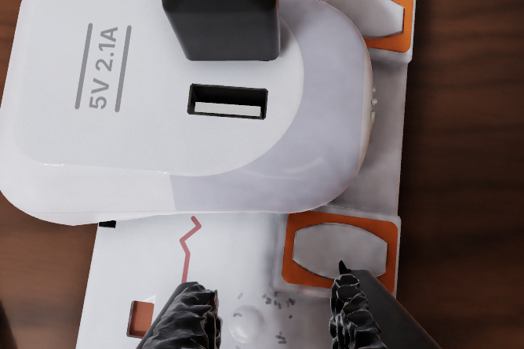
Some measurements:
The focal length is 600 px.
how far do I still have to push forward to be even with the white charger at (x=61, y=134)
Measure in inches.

0.7 inches

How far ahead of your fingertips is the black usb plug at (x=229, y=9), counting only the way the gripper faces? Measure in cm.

0.8 centimetres

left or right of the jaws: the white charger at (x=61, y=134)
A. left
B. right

A.

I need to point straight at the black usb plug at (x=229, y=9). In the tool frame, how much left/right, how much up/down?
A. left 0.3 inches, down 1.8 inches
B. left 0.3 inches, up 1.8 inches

B.

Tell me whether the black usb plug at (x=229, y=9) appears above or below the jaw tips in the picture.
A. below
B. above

B.

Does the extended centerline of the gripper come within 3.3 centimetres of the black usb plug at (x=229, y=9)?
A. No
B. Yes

A.

